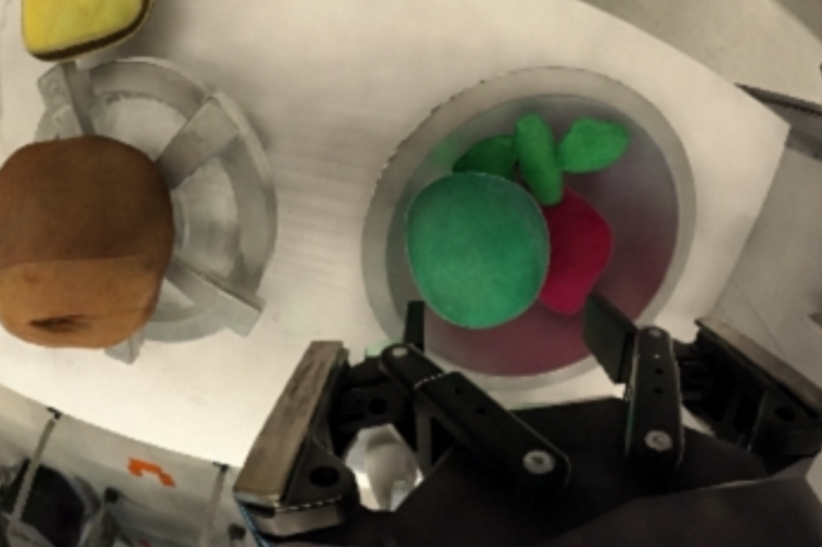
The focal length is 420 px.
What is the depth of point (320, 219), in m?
0.167
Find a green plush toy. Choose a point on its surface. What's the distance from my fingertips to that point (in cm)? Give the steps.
Where the fingertips would meet: at (503, 311), depth ≈ 17.0 cm
Green plush toy: at (460, 261), depth ≈ 16.0 cm
Forward = object depth - fingertip depth = 16.0 - 17.0 = -1.0 cm
Right of the fingertips ≈ -1.8 cm
Down from the fingertips ≈ -2.1 cm
Distance = sqrt(forward^2 + right^2 + down^2) = sqrt((-1.0)^2 + (-1.8)^2 + (-2.1)^2) = 2.9 cm
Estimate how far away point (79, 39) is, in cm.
8.7
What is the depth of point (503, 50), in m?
0.144
